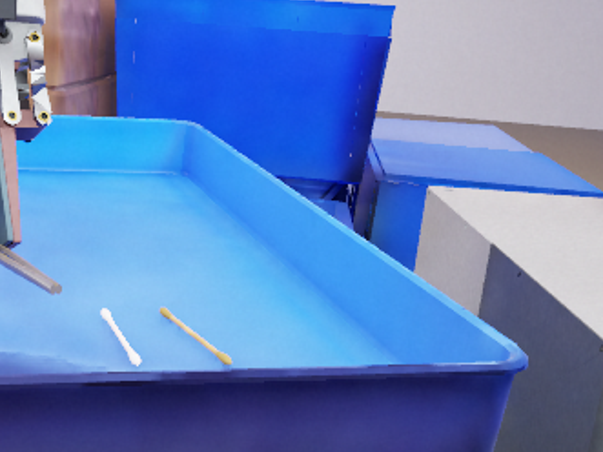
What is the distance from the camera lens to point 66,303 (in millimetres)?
538

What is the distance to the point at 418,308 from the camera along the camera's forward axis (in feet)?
1.62

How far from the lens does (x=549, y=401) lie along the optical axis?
2.273 ft

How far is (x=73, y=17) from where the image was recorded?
5.881 feet

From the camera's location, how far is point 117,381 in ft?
1.11

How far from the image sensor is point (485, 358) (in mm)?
439

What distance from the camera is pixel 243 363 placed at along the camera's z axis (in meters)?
0.49

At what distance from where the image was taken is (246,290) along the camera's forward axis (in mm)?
601

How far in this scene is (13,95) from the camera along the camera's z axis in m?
0.52
